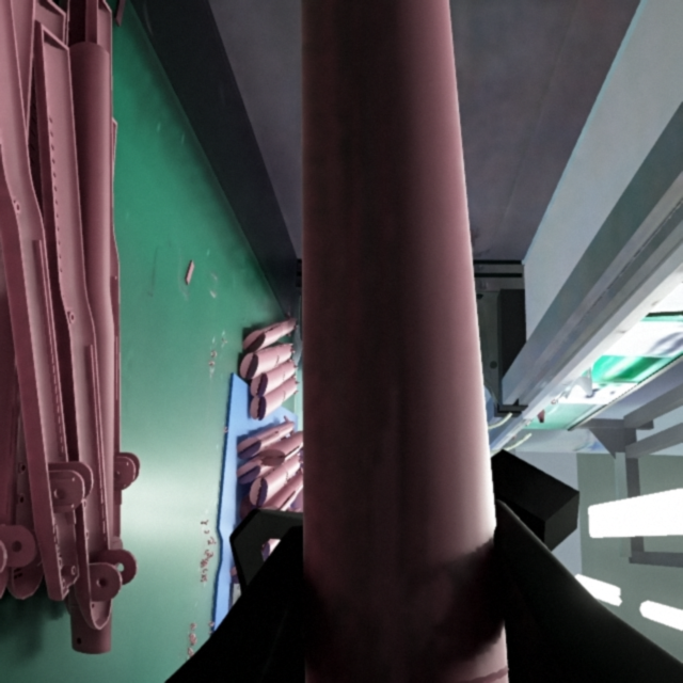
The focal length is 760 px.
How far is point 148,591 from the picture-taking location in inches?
20.79

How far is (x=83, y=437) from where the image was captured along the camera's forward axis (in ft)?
1.157

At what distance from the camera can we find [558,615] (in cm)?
7.5

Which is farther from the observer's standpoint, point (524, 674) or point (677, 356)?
point (677, 356)

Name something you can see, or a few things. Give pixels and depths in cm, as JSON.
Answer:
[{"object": "long pink tube", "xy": [292, 464], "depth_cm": 96.8}, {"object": "long pink trough", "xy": [93, 109], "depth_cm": 36.1}]

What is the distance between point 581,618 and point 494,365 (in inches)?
46.49

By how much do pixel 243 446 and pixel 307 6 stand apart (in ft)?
2.234

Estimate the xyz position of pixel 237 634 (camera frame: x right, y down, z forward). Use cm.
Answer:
(-1.1, 3.2, 8.2)

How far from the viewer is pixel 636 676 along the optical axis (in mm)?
64

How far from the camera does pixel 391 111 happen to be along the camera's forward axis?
12.0 centimetres

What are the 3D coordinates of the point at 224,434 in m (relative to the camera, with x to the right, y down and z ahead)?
(-0.116, 0.093, 0.753)

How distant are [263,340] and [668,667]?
772 millimetres

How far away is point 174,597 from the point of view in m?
0.590

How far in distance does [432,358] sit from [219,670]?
47 mm

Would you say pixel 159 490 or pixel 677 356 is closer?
pixel 159 490

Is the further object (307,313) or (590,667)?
(307,313)

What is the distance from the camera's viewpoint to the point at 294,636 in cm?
9.2

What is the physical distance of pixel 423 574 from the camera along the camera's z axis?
89 millimetres
